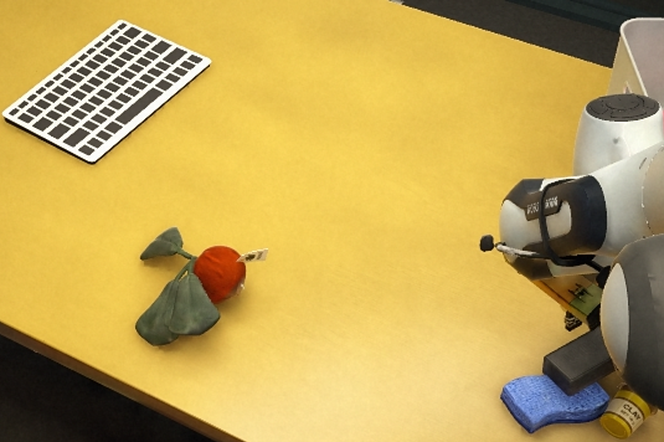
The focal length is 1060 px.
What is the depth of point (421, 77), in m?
1.712
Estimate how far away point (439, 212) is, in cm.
149.9
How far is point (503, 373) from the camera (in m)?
1.306
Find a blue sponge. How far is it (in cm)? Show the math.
Position in the image: (534, 406)
Endpoints: (507, 408), (604, 389)
Apparent size = √((604 - 507)² + (408 - 389)²) = 99 px
Physical size ≈ 11.7 cm
Depth = focal length · physical size / apparent size = 1060 · 11.7 / 99 = 125.3 cm
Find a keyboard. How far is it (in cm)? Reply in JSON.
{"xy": [142, 65], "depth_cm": 172.3}
